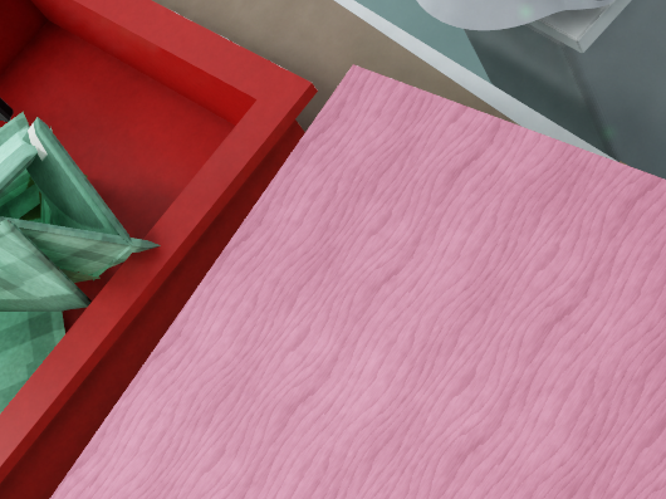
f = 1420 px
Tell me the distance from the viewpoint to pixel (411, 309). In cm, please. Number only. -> 61.1
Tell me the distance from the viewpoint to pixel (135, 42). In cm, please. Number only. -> 81.6
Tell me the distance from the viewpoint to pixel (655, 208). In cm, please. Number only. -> 58.9
